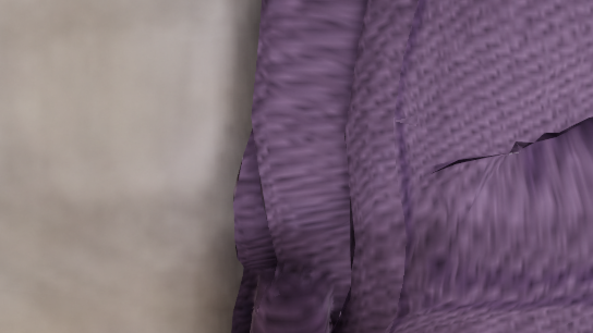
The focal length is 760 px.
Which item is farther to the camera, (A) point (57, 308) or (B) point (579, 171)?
(A) point (57, 308)

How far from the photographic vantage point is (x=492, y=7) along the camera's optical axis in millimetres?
71

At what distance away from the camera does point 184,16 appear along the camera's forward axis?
8.1cm

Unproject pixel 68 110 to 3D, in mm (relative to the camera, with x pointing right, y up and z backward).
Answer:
(-26, 6, -86)

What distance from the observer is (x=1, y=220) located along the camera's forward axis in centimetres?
9.3

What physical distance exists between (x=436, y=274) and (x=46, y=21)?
5.0 cm

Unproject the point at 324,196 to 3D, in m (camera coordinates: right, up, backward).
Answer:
(0.003, -0.003, -0.080)

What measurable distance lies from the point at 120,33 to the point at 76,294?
0.115ft

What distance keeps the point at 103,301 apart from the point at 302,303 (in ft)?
0.101

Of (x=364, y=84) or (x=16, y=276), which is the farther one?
(x=16, y=276)

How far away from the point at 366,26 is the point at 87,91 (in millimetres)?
33

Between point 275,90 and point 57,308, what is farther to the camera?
point 57,308

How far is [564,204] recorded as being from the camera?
78mm

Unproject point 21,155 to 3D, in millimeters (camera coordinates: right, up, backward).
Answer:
(-32, 1, -89)

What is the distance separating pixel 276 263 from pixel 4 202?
0.035 m

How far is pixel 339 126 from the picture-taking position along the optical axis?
0.077 meters

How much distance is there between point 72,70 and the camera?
0.277 ft

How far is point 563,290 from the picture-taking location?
0.269 feet

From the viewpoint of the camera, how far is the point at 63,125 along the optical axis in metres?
0.087

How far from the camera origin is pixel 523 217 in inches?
3.11
